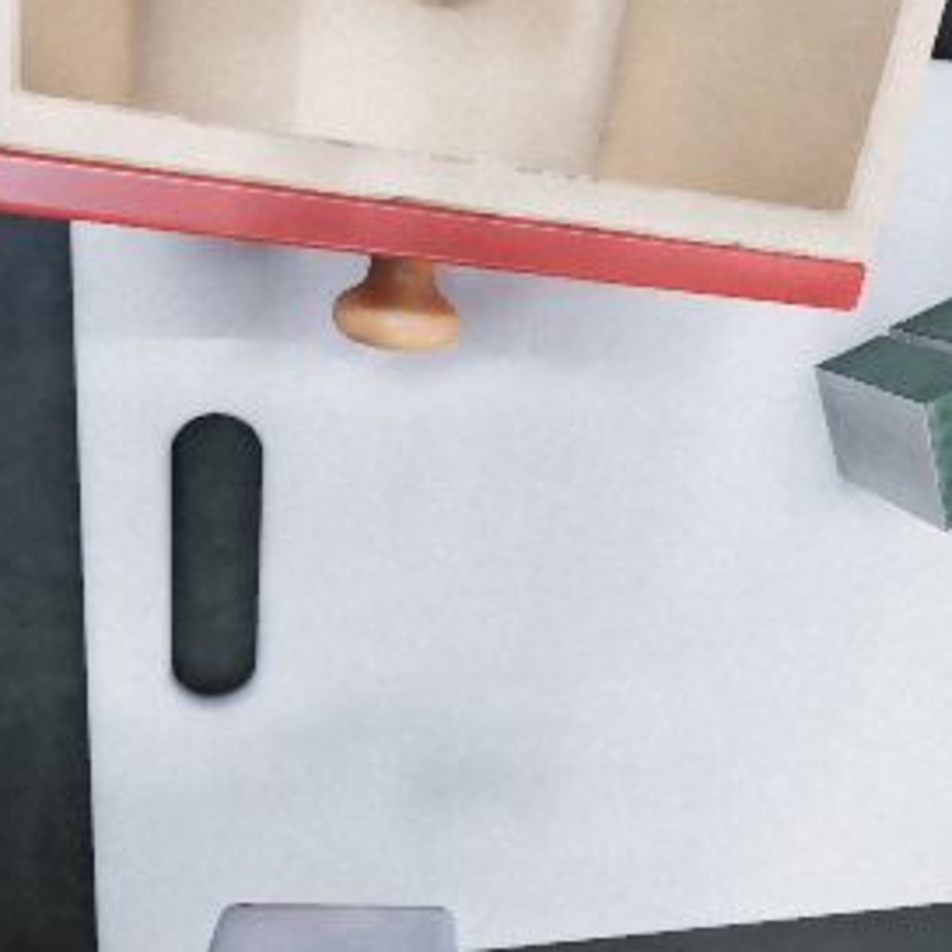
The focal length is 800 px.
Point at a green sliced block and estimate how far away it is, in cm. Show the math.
Pixel: (950, 439)
Opposite edges: (905, 339), (931, 524)
Size in the image = sqrt((931 - 905)**2 + (524 - 339)**2) = 187 px
True size ~ 4.6 cm
Distance = focal length * true size / size in the image = 800 * 4.6 / 187 = 19.7 cm
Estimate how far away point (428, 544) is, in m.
0.210
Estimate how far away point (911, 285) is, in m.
0.212
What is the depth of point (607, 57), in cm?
17.3
